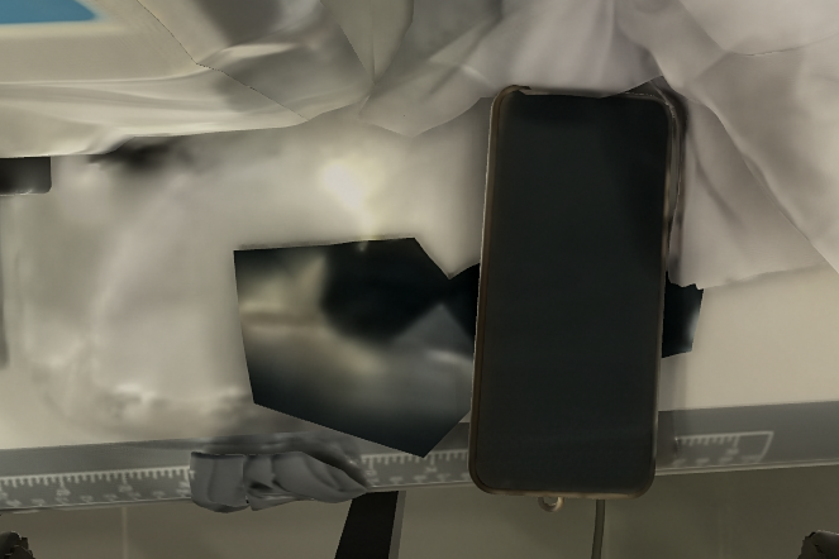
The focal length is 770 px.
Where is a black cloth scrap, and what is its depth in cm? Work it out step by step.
Location: (390, 301)
Edges: (345, 433), (357, 241)
Size in pixels = sqrt((357 - 345)**2 + (433 - 241)**2) = 192 px
Real size ~ 7.7 cm
Distance from the camera = focal length * real size / size in pixels = 770 * 7.7 / 192 = 30.9 cm
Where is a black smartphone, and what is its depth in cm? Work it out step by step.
Location: (548, 209)
Edges: (559, 496), (582, 96)
Size in pixels = sqrt((582 - 559)**2 + (496 - 96)**2) = 401 px
Real size ~ 15.4 cm
Distance from the camera = focal length * real size / size in pixels = 770 * 15.4 / 401 = 29.6 cm
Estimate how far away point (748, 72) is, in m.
0.257
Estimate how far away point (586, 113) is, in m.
0.300
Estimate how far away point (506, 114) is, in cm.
29.7
